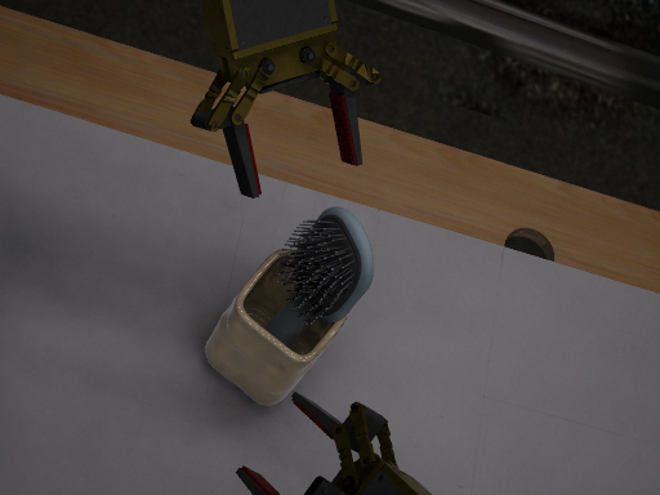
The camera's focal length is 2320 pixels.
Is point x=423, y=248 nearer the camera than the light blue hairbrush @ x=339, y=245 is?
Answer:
No
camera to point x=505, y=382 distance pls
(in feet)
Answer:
6.6 ft
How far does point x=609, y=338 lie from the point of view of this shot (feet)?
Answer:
6.8 ft
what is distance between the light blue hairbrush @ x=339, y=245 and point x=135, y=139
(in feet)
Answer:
1.0 ft
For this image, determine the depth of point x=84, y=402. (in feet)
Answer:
6.2 ft
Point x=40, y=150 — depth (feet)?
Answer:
6.5 ft
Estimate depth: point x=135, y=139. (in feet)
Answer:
6.6 ft
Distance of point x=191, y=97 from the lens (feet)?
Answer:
6.8 ft
